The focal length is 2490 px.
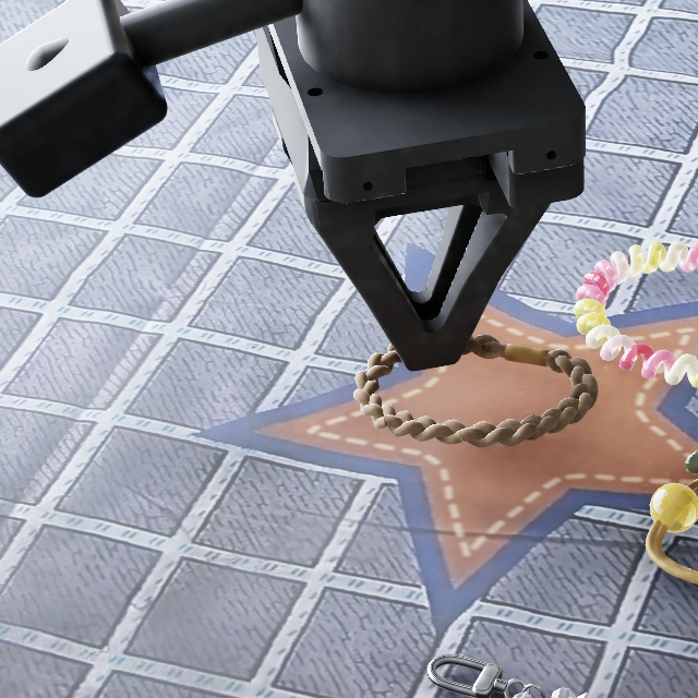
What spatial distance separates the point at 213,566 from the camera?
65.0 cm

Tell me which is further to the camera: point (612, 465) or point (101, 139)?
point (612, 465)

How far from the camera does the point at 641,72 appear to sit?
83.3cm

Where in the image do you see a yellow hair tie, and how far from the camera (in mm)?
(675, 513), 641 mm

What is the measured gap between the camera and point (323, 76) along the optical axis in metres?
0.614

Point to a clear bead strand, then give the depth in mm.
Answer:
[492, 676], 605 mm

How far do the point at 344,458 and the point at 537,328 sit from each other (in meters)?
0.078

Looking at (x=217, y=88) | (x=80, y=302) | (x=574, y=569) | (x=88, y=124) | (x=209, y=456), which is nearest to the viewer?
(x=88, y=124)

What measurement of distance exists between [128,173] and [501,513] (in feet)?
0.676

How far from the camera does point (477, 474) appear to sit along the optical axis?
2.203 ft

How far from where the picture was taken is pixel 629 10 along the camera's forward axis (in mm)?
866

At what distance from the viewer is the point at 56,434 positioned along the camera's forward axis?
0.696 metres

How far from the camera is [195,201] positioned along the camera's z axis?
785mm

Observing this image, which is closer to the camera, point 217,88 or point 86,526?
point 86,526

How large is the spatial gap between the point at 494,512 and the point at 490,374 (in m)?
0.060

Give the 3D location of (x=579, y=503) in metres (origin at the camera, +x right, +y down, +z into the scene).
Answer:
(0.061, 0.041, 0.660)

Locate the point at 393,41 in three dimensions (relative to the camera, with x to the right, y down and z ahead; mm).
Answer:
(11, -74, 597)

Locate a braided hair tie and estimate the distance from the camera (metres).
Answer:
(478, 434), 0.653 metres

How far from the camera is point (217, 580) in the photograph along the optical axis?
0.646 metres

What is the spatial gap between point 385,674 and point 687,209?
0.718ft
